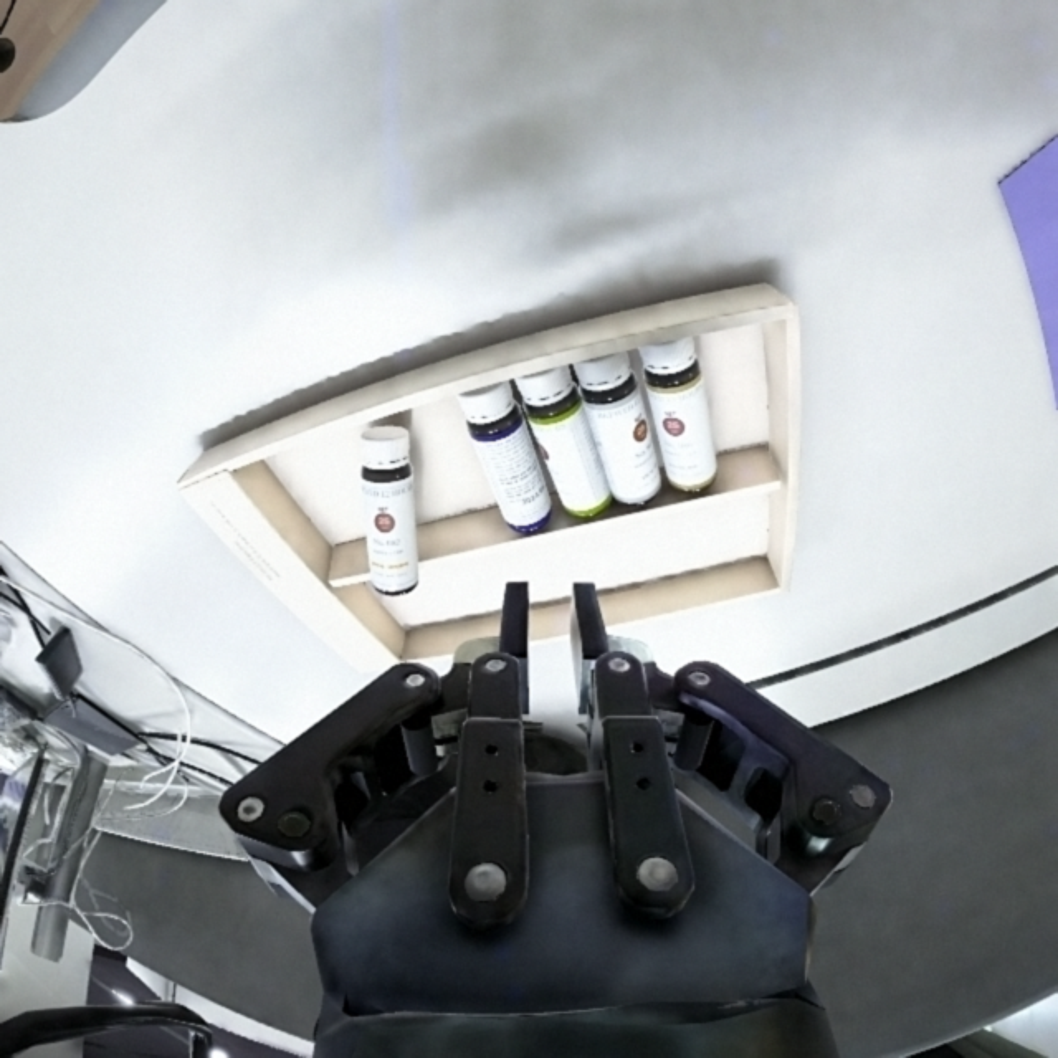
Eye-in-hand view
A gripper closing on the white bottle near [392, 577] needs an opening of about 23 mm.
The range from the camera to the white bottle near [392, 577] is 245 mm.
